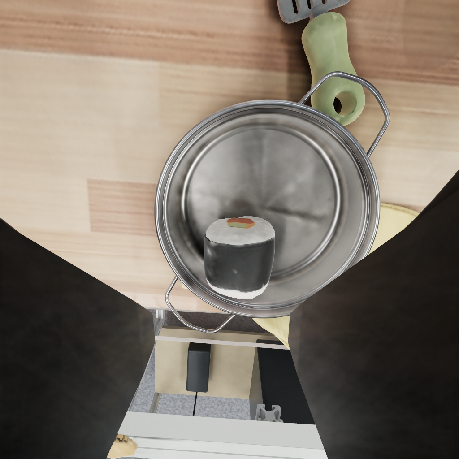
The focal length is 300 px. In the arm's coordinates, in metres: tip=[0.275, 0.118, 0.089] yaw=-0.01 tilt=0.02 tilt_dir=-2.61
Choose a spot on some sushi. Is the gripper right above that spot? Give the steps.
Sushi: pixel (252, 254)
Going straight down, the gripper lands at: (224, 276)
Error right in the image ≈ 0.013 m
Error up in the image ≈ 0.011 m
Image right, in the arm's axes = (cos(yaw), sin(yaw)) = (cos(-0.01), sin(-0.01)) = (1.000, -0.010)
Image up, in the arm's axes = (-sin(yaw), cos(yaw)) = (0.010, 1.000)
Move = error right × image right + error up × image up = 0.013 × (1.000, -0.010) + 0.011 × (0.010, 1.000) = (0.013, 0.011) m
Target = tip + move = (0.275, 0.118) + (0.013, 0.011) = (0.288, 0.129) m
Length of the move = √(0.013² + 0.011²) = 0.017 m
Lined up (within 0.02 m)? 0.017 < 0.02, so yes
